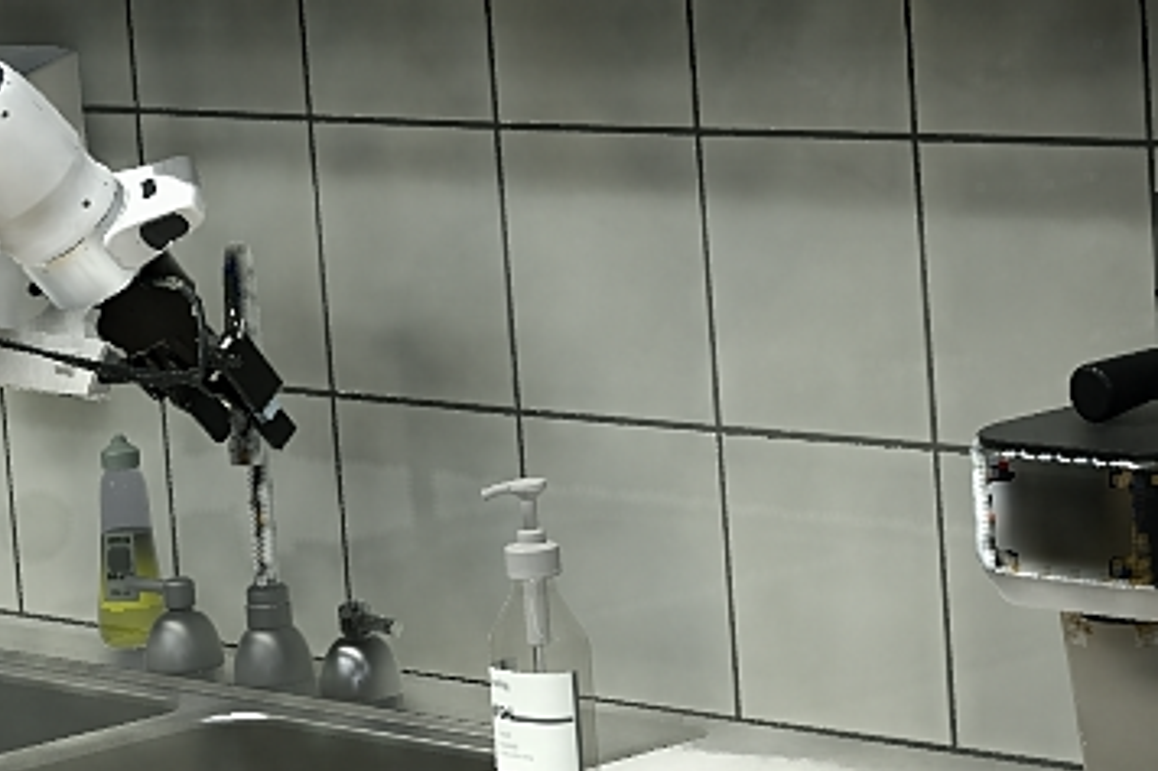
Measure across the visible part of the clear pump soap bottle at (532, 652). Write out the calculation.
True size ≈ 6.9 cm
Edges: (488, 656), (591, 648)
Apparent size = √((591 - 488)² + (656 - 648)²) = 103 px
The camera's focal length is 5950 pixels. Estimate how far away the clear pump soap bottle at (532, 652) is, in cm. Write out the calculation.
Distance = focal length · true size / apparent size = 5950 · 6.9 / 103 = 398.6 cm
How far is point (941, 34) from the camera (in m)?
3.780
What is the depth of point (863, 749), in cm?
392.5
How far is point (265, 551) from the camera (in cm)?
428.8
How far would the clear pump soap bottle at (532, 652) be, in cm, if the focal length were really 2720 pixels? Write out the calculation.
Distance = focal length · true size / apparent size = 2720 · 6.9 / 103 = 182.2 cm
